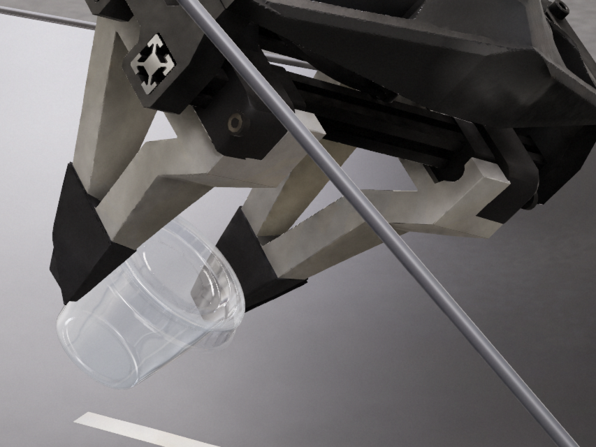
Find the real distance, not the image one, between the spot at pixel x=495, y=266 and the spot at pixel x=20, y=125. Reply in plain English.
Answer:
approx 253 millimetres
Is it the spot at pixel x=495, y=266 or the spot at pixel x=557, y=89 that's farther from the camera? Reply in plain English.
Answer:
The spot at pixel x=495, y=266 is deeper.
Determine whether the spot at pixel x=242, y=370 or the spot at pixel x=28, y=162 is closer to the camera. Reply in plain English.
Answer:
Looks like the spot at pixel x=242, y=370.
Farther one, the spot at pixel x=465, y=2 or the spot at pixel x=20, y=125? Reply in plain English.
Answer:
the spot at pixel x=20, y=125
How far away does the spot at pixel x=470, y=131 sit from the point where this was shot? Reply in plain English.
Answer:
The camera is 669 millimetres from the spot at pixel x=470, y=131.
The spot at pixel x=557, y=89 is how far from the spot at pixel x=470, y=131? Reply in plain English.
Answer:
Around 39 millimetres, point to point.
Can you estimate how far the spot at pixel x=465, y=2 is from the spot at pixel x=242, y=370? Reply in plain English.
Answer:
Around 358 millimetres.
